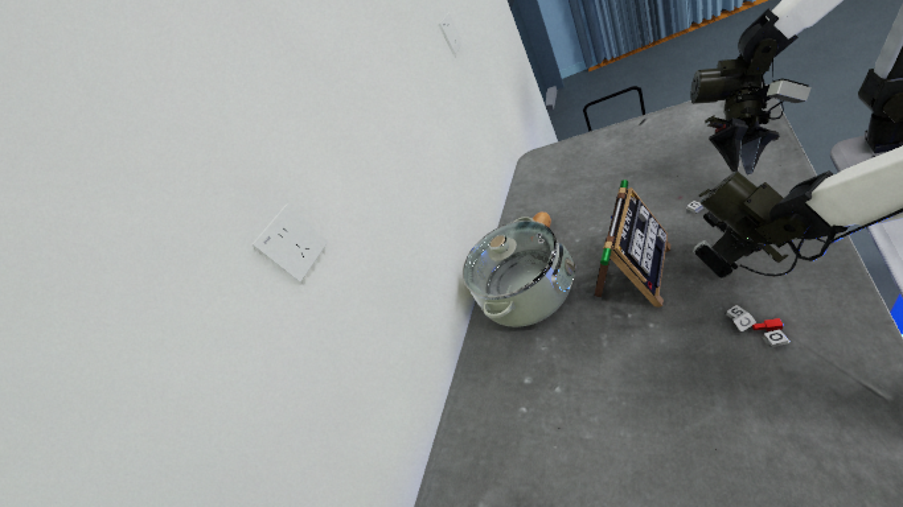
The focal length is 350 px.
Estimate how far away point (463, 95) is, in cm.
106.8
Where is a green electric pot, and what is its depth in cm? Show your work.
Pixel: (530, 308)
Edges: (487, 316), (574, 264)
Size in pixels = sqrt((574 - 487)**2 + (316 - 264)**2) = 101 px
Actual size ~ 22.5 cm
Depth = focal length * actual size / size in pixels = 350 * 22.5 / 101 = 78.0 cm
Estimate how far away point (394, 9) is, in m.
0.83
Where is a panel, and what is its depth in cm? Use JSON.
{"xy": [637, 247], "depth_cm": 66.8}
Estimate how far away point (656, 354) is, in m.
0.66
